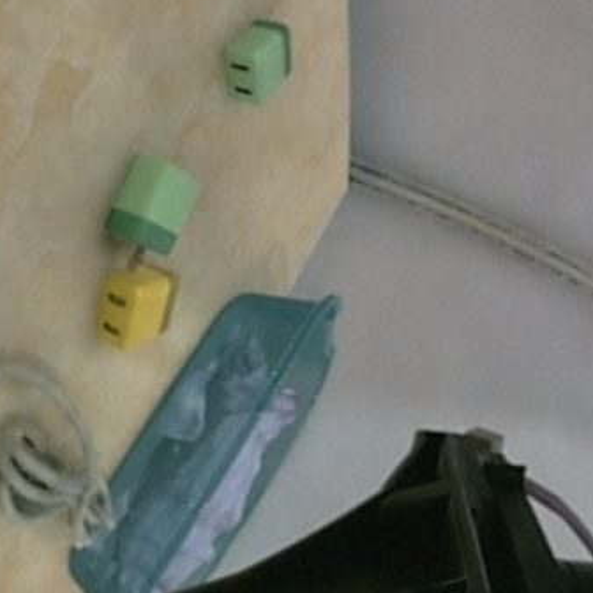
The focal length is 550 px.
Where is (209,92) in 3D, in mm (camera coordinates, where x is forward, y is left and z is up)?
(320, 48, 126)

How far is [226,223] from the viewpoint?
421 millimetres

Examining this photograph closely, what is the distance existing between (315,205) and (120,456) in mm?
360

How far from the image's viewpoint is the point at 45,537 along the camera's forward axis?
1.111 ft

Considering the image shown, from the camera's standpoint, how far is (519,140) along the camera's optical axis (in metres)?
0.594

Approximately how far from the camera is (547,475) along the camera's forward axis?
59.8cm

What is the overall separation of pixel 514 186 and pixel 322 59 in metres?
0.320

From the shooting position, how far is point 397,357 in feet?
2.191

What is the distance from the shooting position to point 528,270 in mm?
715

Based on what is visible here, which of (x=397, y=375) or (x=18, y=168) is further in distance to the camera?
(x=397, y=375)

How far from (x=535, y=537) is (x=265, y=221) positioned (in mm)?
410

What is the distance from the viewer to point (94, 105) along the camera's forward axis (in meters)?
0.230

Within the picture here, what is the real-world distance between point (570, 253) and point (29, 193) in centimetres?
69.4

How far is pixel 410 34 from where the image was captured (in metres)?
0.545

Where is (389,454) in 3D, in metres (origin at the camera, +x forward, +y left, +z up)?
(0.617, -0.113, -0.178)

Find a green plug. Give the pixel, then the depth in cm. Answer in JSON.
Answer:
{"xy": [140, 219], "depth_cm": 26.3}

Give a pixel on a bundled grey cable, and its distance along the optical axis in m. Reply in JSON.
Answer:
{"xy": [27, 491], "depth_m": 0.227}
